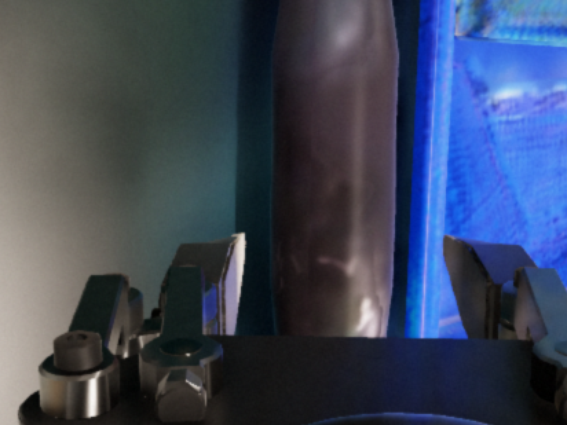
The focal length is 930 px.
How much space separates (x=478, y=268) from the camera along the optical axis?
185mm

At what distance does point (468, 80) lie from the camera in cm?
32.3

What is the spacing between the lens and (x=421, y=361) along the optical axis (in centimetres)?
13.4

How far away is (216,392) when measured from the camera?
0.122 metres

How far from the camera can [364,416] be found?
93 millimetres

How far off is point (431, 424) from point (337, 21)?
0.176 metres

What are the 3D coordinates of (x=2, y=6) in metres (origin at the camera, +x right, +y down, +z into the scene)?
(-0.070, -0.051, 0.230)

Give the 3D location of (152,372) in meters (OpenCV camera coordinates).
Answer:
(-0.017, 0.020, 0.120)

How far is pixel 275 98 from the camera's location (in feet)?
0.865

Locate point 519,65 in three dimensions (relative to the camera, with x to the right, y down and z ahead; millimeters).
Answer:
(87, -54, 337)

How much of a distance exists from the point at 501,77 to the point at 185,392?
247mm

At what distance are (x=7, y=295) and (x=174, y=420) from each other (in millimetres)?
142

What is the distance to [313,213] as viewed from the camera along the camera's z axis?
259 mm

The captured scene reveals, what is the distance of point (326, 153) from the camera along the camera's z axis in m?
0.255

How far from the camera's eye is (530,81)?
1.122ft
